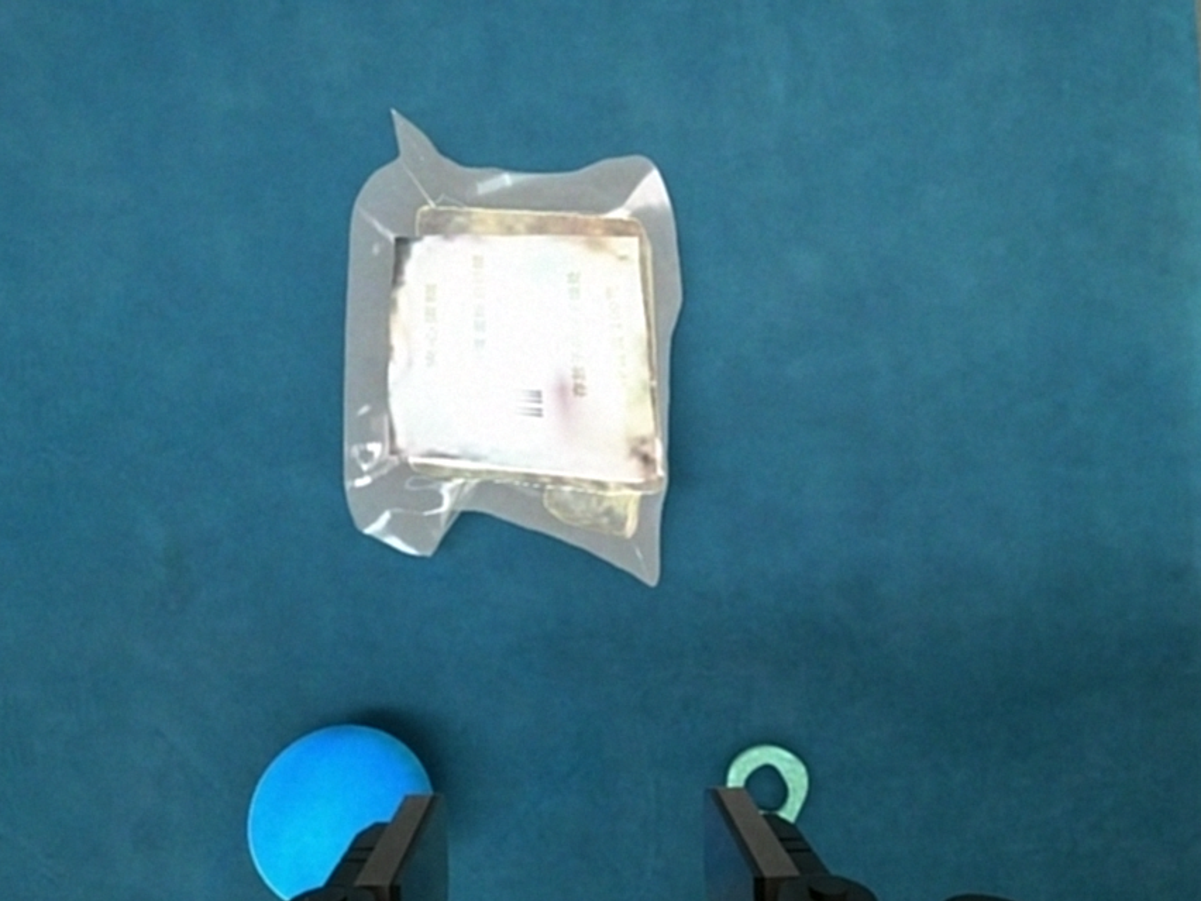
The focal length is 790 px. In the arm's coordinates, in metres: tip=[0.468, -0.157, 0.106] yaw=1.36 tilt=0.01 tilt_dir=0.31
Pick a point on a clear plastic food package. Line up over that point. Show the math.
Clear plastic food package: pixel (512, 406)
Where the gripper would land: (567, 652)
Offset right in the picture ≈ -0.016 m
Offset up in the picture ≈ 0.093 m
Picture right, in the arm's axes = (cos(yaw), sin(yaw)) = (cos(1.36), sin(1.36)) = (0.209, 0.978)
Picture up, in the arm's axes = (-sin(yaw), cos(yaw)) = (-0.978, 0.209)
Move = offset right × picture right + offset up × picture up = -0.016 × (0.209, 0.978) + 0.093 × (-0.978, 0.209) = (-0.094, 0.004) m
New position = tip + move = (0.468, -0.157) + (-0.094, 0.004) = (0.374, -0.153) m
Length of the move = √((-0.094)² + 0.004²) = 0.094 m
Lined up before the move (within 0.02 m)? 0.094 ≥ 0.02, so no
